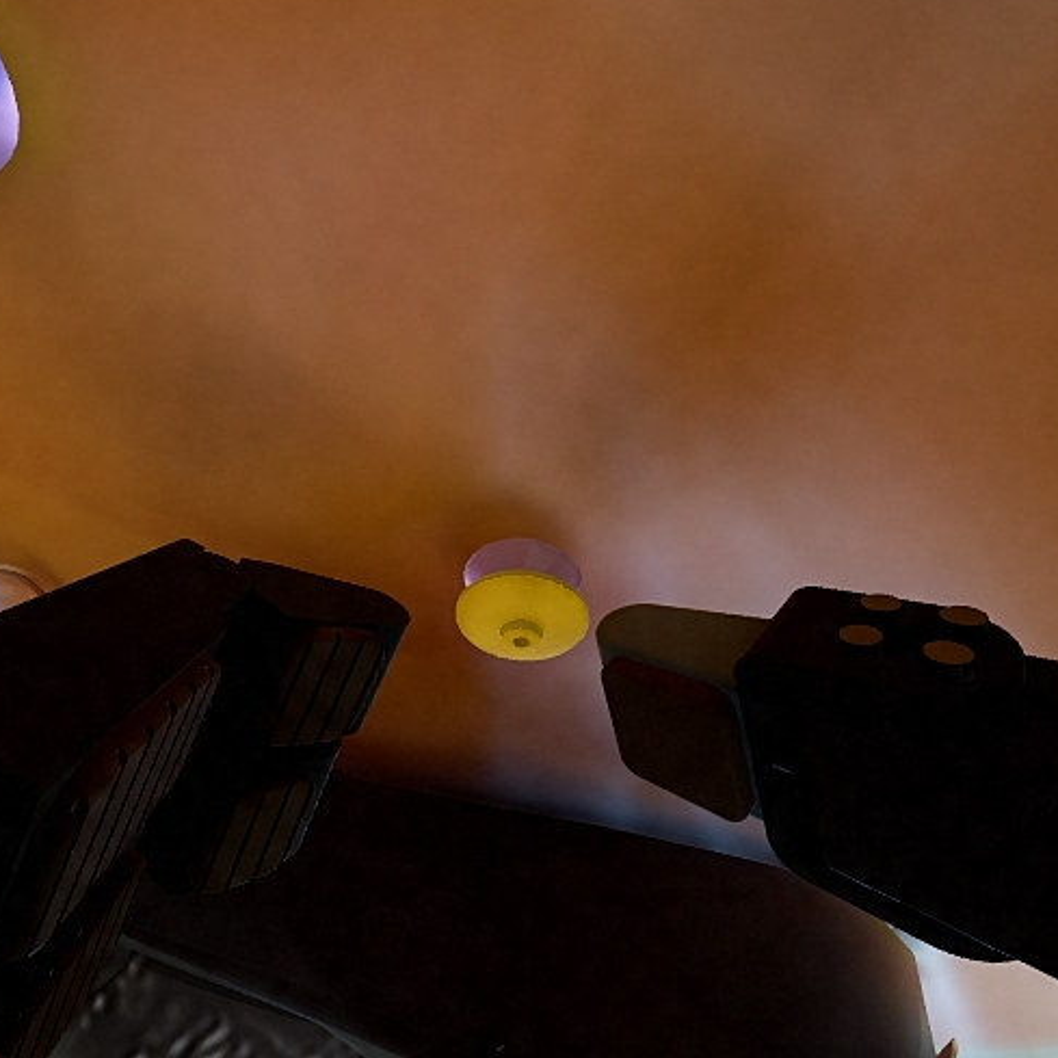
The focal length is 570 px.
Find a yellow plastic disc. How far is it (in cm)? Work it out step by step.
Location: (513, 585)
Edge pixels: (459, 599), (584, 599)
Size in pixels = 584 - 459 = 125 px
True size ~ 2.2 cm
Depth = focal length * true size / size in pixels = 570 * 2.2 / 125 = 10.0 cm
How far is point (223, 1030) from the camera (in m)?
0.130
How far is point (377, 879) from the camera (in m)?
0.151
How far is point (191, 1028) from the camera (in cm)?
13.1
